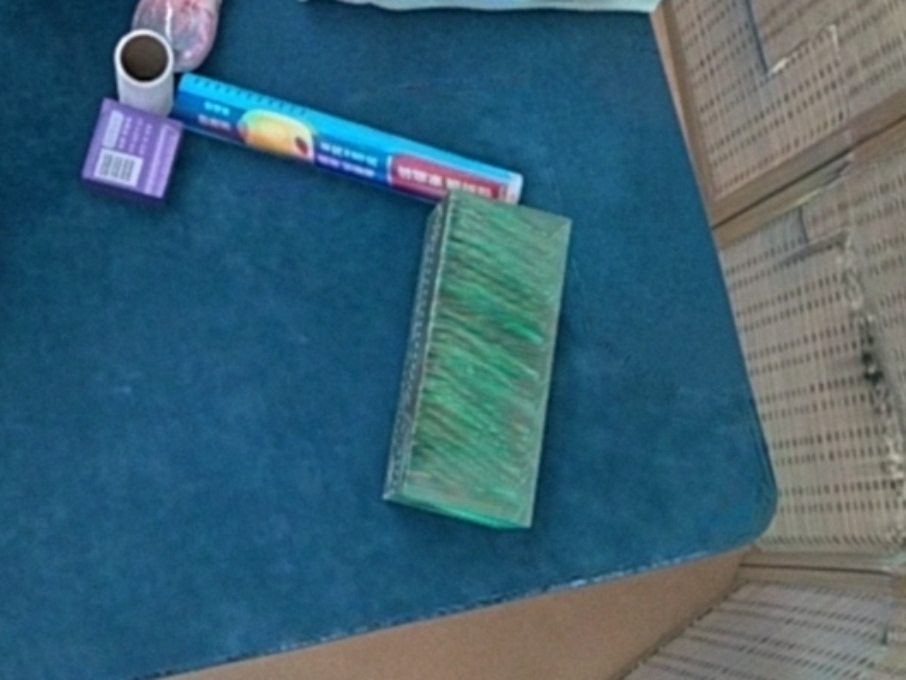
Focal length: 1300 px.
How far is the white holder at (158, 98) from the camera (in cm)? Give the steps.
Real size ≈ 6.6 cm
Edge pixels: (143, 30), (143, 109)
Size in pixels = 109 - 30 = 79 px
Distance = focal length · real size / size in pixels = 1300 · 6.6 / 79 = 108.6 cm
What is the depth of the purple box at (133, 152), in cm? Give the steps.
Real size ≈ 7.4 cm
Edge pixels: (120, 198), (145, 111)
Size in pixels = √((145 - 120)² + (198 - 111)²) = 91 px
Distance = focal length · real size / size in pixels = 1300 · 7.4 / 91 = 105.7 cm
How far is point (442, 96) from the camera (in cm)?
113.8
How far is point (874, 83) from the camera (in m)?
1.48
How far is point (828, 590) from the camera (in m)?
1.57
